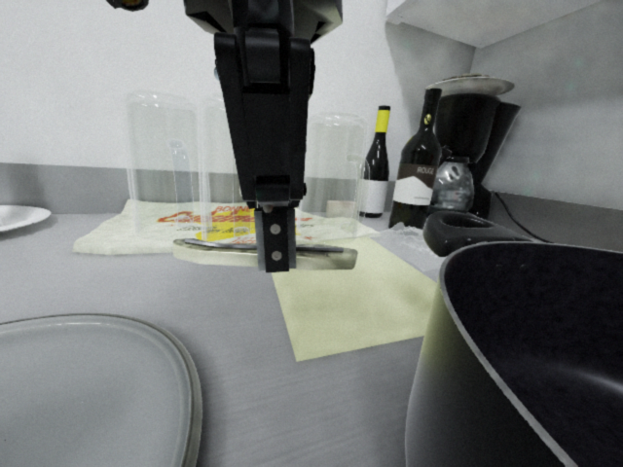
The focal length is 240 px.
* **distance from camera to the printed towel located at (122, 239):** 36.5 centimeters.
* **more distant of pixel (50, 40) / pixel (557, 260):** Pixel (50, 40).
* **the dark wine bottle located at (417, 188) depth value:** 48.1 centimeters.
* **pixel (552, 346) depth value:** 18.1 centimeters.
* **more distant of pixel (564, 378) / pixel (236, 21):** Pixel (564, 378).
